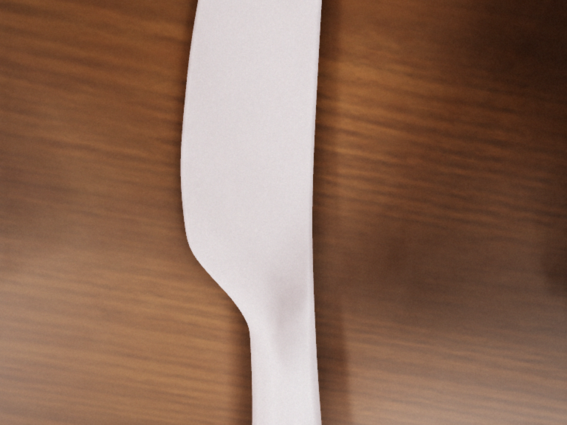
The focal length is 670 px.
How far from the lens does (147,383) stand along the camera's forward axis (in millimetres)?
126

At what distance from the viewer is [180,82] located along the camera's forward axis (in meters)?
0.105

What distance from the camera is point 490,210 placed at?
0.115 meters

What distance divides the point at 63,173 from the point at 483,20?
0.071m

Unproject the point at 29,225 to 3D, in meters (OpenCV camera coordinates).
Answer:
(-0.043, 0.002, 0.114)

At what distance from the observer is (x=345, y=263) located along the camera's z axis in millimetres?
118

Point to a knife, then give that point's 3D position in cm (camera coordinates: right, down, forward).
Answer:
(235,218), at (-0.8, 0.1, 10.9)

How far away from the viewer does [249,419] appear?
0.130m

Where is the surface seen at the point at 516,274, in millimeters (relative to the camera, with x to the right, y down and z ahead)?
(42, 11, 119)

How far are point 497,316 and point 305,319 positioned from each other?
3.7 centimetres

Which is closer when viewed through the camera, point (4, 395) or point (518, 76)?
point (518, 76)

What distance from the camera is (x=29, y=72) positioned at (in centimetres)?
10.4

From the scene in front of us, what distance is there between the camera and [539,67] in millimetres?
106

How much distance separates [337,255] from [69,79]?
2.09 inches

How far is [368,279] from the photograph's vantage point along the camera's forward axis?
0.119 meters

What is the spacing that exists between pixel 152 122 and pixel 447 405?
77 mm

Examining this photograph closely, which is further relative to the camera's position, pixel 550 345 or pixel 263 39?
pixel 550 345

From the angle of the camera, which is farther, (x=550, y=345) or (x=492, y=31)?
(x=550, y=345)
